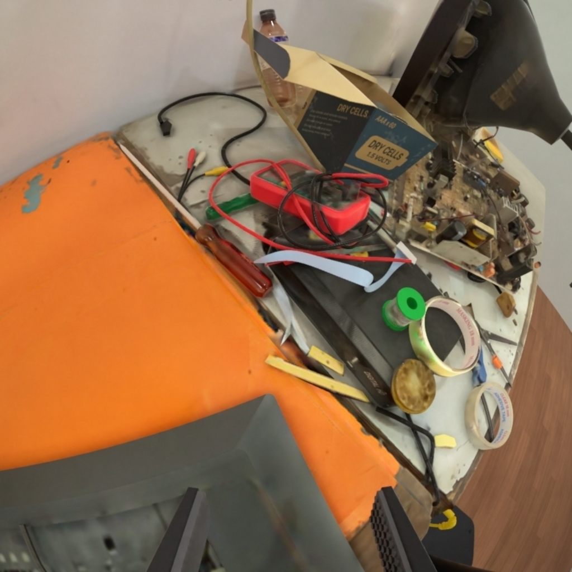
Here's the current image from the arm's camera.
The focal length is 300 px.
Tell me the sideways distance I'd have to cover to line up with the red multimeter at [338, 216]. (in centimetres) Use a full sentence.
The lateral offset of the red multimeter at [338, 216] from the gripper fingertips is 5.1cm right.
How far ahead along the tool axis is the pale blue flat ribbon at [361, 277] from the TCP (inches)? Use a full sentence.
Ignoring sideways offset, the pale blue flat ribbon at [361, 277] is ahead of the fingertips along the approach axis by 5.1in.
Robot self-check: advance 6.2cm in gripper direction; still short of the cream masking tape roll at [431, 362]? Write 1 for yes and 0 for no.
1
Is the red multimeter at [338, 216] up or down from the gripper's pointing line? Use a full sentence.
In the gripper's own frame, the vertical direction toward the red multimeter at [338, 216] is up.
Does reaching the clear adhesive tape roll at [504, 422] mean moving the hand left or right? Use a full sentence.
Measured against the claw, the clear adhesive tape roll at [504, 422] lies right.
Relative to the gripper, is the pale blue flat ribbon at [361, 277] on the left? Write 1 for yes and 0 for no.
0
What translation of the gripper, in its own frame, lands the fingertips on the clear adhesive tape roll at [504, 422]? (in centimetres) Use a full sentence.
In gripper coordinates, the offset from the fingertips to the clear adhesive tape roll at [504, 422] is 28.7cm right, 11.4cm down and 16.9cm forward.
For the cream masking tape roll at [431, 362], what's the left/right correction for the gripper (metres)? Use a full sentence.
Lining my fingers up with the cream masking tape roll at [431, 362] takes a sideways move of 0.139m right.
